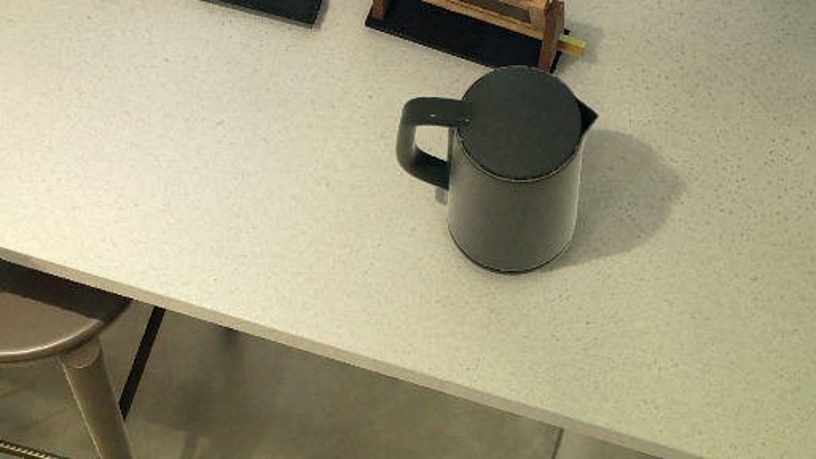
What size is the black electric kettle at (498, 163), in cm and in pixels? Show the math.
Physical size ≈ 19.1 cm
Edges: (395, 141), (579, 182)
Apparent size = √((579 - 395)² + (182 - 141)²) = 189 px
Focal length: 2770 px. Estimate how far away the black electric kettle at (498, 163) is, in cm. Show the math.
Depth = focal length × physical size / apparent size = 2770 × 19.1 / 189 = 279.9 cm
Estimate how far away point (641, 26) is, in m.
3.056
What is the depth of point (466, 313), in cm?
291.9
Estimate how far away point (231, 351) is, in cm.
377.5
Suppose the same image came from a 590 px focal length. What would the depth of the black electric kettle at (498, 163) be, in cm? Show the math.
Depth = focal length × physical size / apparent size = 590 × 19.1 / 189 = 59.6 cm
